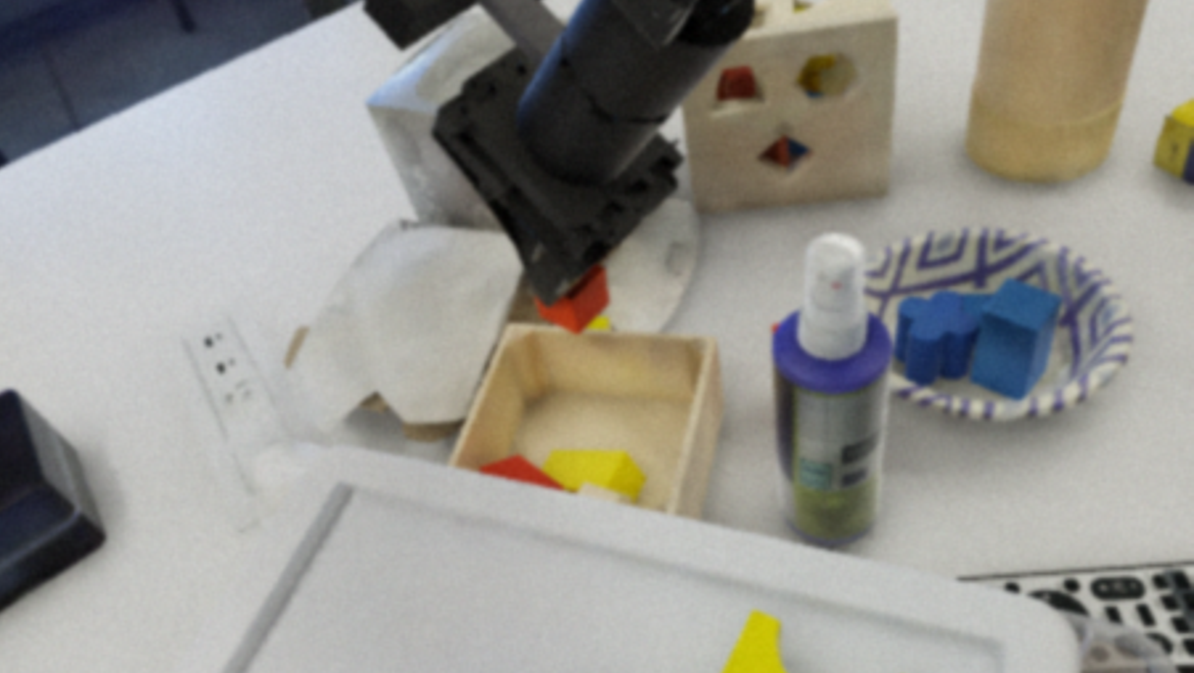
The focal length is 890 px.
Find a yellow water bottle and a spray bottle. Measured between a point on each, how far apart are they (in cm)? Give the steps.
Yellow water bottle: pixel (1081, 33), depth ≈ 53.7 cm
Spray bottle: pixel (814, 396), depth ≈ 38.6 cm
Offset in the image plane ≈ 29.9 cm
Depth offset = 53.7 - 38.6 = 15.1 cm
Distance = √(offset in the image plane² + depth offset²) = √(29.9² + 15.1²) = 33.5 cm
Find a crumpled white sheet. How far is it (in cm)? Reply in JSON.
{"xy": [416, 290], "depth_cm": 57.0}
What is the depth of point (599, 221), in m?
0.399
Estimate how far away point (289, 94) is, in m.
0.994
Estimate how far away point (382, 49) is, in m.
1.015
